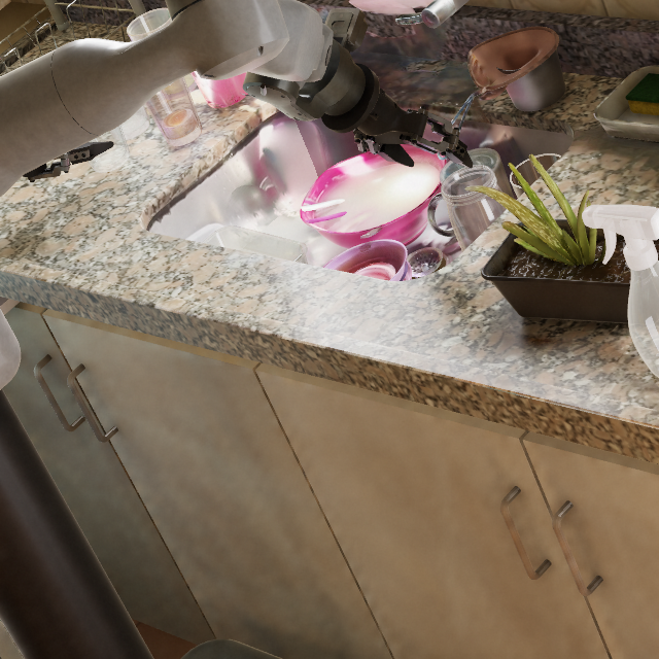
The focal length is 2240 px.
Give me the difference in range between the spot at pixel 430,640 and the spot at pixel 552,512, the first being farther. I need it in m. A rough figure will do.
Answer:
0.4 meters
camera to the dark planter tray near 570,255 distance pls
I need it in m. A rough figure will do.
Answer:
2.3 meters
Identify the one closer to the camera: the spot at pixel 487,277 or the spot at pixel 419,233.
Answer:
The spot at pixel 487,277
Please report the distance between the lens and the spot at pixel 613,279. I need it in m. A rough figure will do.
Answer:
2.2 meters
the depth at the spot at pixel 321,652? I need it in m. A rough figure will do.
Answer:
3.1 meters
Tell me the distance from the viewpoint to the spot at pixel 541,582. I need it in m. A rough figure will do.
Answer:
2.5 meters
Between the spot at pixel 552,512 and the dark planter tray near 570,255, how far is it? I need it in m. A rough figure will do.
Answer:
0.3 meters
